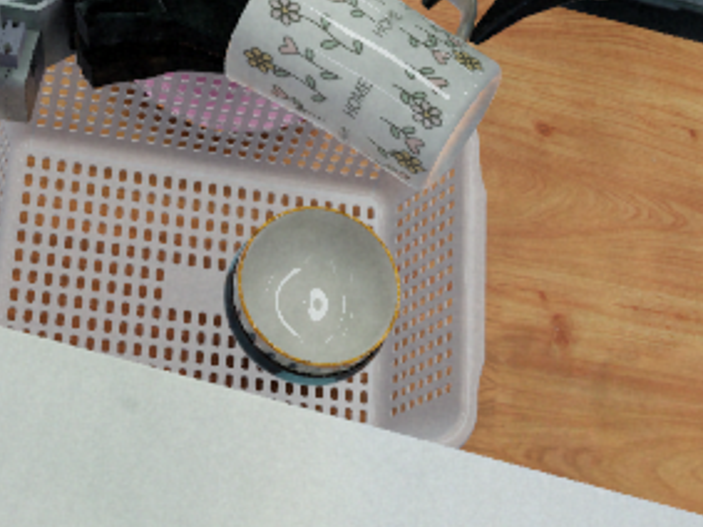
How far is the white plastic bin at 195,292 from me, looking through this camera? About 108.2 cm.
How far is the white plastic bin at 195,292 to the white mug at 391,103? About 35.9 cm.
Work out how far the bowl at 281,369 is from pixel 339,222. About 11.1 cm.
